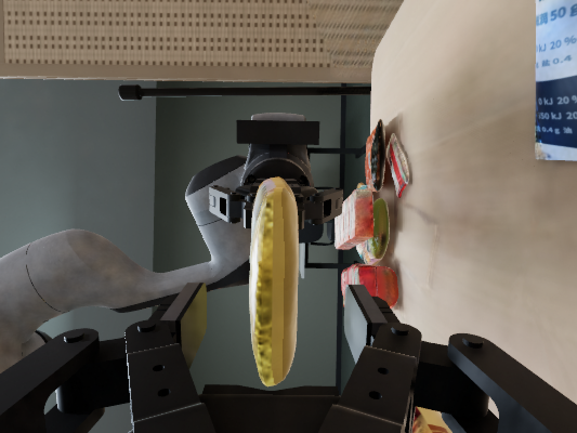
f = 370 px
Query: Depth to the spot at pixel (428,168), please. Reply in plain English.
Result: 511 millimeters.
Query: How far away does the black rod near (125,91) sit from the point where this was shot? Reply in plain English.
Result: Approximately 894 millimeters.
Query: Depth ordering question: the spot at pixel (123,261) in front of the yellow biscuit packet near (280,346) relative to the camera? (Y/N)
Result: N
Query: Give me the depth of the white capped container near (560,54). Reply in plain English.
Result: Roughly 235 millimeters from the viewpoint.
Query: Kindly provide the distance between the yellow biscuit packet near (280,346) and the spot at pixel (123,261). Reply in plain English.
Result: Somewhere around 426 millimeters.
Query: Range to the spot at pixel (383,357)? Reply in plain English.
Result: About 86 millimeters from the camera.
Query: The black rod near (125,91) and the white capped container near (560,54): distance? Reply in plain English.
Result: Approximately 896 millimeters.
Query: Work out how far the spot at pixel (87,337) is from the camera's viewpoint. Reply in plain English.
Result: Around 102 millimeters.
